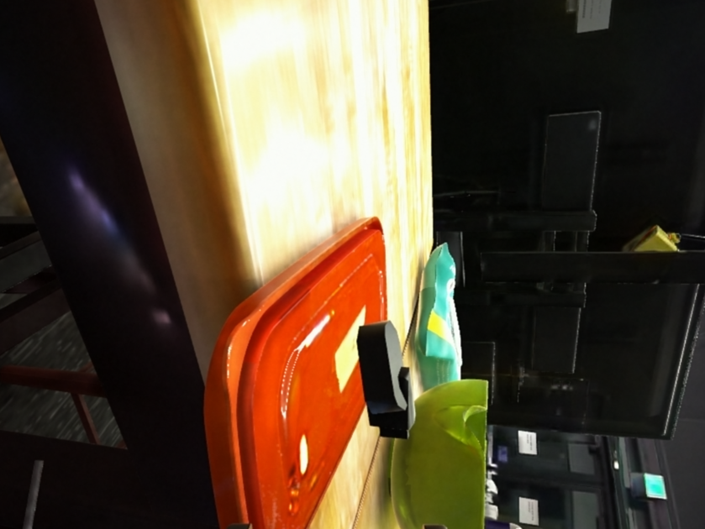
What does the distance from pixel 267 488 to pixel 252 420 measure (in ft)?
0.10

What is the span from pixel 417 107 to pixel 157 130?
1.535 feet

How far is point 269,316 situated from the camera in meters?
0.18

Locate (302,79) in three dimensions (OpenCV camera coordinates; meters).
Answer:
(-0.024, -0.088, 0.238)

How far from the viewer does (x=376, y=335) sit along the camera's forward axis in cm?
7.1

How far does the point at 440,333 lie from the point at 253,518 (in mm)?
454

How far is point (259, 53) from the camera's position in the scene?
193 millimetres

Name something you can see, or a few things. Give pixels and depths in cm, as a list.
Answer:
- red plastic lid (268, 436): 17.0 cm

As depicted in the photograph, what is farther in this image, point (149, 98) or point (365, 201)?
point (365, 201)

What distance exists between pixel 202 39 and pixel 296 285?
101 millimetres

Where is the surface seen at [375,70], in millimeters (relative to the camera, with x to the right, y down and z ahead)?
(17, -148, 382)

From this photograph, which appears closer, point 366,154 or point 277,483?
point 277,483

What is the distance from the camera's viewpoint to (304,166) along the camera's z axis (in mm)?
242

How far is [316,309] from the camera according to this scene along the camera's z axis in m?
0.22

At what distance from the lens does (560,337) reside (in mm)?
1657

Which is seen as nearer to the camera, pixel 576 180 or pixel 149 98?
pixel 149 98

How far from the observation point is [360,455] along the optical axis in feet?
1.20

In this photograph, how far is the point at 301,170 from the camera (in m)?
0.24
